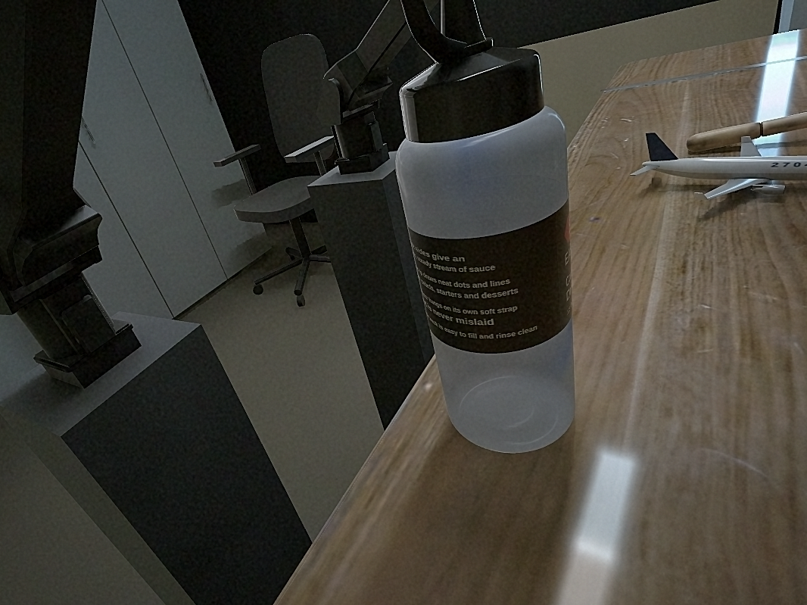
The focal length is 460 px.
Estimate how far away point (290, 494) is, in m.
1.324
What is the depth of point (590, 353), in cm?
25.7
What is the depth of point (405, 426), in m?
0.248
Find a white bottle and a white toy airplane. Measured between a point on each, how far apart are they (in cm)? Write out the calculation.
White bottle: at (493, 226), depth ~ 15.6 cm
White toy airplane: at (743, 173), depth ~ 35.6 cm
Offset across the image ~ 26.8 cm
Depth offset = 35.6 - 15.6 = 20.0 cm
Total distance = sqrt(offset across the image**2 + depth offset**2) = sqrt(26.8**2 + 20.0**2) = 33.4 cm
